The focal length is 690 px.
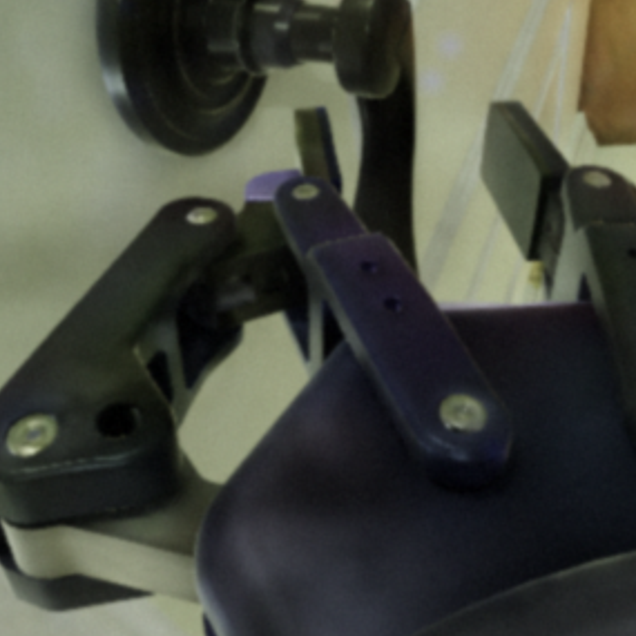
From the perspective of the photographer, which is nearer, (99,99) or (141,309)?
(141,309)

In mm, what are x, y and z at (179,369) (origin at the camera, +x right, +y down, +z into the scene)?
(-21, 7, 110)

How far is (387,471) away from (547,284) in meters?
0.07

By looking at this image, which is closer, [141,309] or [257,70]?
[141,309]

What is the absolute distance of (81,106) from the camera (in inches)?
5.42

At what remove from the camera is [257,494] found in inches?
3.08

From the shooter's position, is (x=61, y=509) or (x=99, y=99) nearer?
(x=61, y=509)

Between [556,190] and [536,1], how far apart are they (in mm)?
582

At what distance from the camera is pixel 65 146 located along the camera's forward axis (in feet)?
0.45

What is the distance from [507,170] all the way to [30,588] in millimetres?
117

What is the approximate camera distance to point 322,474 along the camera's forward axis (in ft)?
0.26

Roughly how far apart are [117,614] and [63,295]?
11.1cm

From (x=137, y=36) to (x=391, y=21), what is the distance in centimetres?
5.3

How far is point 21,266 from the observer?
0.449 ft

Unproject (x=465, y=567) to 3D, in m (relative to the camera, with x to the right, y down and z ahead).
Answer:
(0.014, 0.023, 0.072)

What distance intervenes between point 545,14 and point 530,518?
676mm

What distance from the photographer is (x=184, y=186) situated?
0.18m

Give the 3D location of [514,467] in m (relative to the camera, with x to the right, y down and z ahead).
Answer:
(0.022, 0.016, 0.080)

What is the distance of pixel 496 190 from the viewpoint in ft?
0.53

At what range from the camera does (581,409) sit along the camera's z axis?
0.283ft

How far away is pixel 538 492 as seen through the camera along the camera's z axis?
3.06 inches
